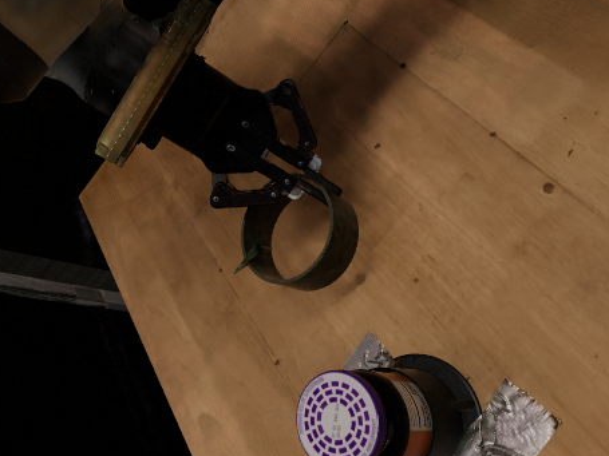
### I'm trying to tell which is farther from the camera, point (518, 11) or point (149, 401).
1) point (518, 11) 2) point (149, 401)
2) point (149, 401)

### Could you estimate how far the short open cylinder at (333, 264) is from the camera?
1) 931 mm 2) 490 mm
2) 490 mm

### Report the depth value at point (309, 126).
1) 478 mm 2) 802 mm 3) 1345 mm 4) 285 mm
1) 478 mm

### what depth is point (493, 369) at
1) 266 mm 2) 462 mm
2) 462 mm

